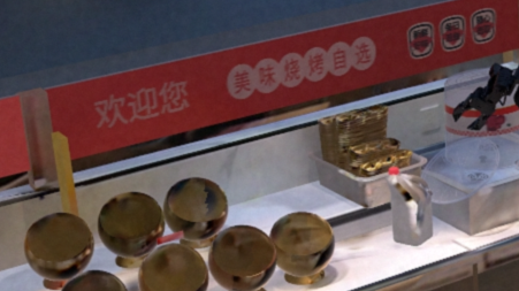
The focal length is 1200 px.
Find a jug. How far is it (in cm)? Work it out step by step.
Pixel: (417, 205)
Edges: (407, 175), (416, 246)
Size in the image = √((416 - 407)² + (246 - 175)²) = 72 px
Real size ≈ 23.8 cm
Depth = focal length · real size / size in the image = 1200 · 23.8 / 72 = 396.7 cm
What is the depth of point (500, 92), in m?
3.75
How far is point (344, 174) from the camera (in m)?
4.02
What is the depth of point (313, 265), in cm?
369.4
